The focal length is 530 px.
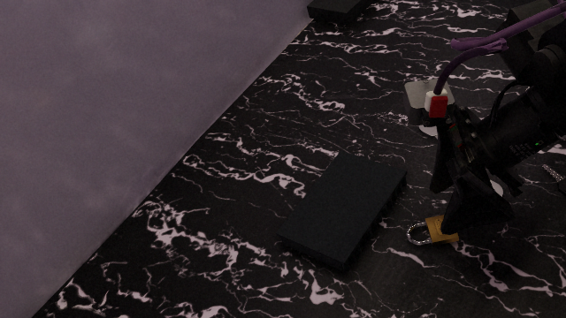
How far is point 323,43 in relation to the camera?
1008 mm

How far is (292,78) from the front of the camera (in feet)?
3.131

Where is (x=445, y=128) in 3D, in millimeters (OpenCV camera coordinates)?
(175, -33, 575)

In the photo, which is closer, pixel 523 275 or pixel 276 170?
pixel 523 275

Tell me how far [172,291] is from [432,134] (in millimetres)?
416

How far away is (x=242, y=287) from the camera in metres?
0.662

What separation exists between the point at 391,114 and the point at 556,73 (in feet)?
1.295

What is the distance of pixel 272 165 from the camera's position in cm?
80.5

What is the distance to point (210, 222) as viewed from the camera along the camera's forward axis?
75.5 cm

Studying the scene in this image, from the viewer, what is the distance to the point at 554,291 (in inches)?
21.96

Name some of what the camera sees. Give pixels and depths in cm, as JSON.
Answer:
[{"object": "brass padlock", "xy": [436, 237], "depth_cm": 62.8}, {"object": "key", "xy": [561, 184], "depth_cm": 64.2}, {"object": "black box", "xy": [366, 191], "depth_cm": 69.0}]

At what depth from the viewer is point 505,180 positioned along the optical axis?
53.1 cm

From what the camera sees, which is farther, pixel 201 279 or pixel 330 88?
pixel 330 88

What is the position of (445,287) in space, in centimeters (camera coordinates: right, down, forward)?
(18.0, 14.3, 59.2)

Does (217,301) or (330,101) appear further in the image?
(330,101)

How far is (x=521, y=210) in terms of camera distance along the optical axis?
0.637 metres

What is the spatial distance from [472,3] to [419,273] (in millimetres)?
582

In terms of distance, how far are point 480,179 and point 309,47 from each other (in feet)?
1.863
